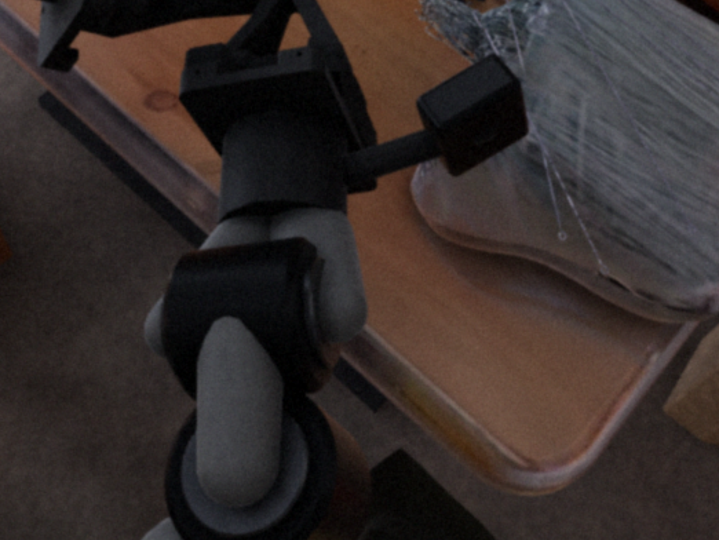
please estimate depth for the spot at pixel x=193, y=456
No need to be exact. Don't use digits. thirty-two centimetres
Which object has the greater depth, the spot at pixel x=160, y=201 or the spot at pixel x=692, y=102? the spot at pixel x=160, y=201
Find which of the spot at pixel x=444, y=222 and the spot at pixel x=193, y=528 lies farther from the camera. the spot at pixel x=444, y=222
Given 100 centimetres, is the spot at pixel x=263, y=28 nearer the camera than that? yes
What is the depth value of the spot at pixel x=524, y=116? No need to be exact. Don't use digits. thirty-nine centimetres
